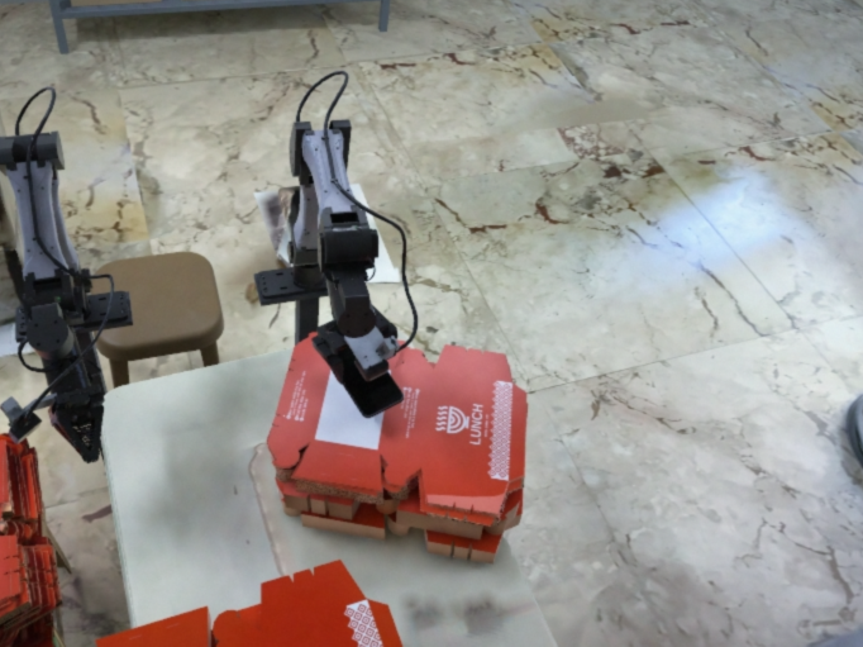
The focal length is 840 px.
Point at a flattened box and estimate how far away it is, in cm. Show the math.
Pixel: (471, 409)
Edges: (277, 408), (524, 432)
Span in the image = √((524 − 277)² + (432 − 408)²) = 248 px
Real span ≈ 41.1 cm
Depth = focal length × real span ÷ span in the image = 840 × 41.1 ÷ 248 = 139.2 cm
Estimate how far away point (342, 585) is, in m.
1.10
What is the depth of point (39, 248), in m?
1.27
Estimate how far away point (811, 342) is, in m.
2.77
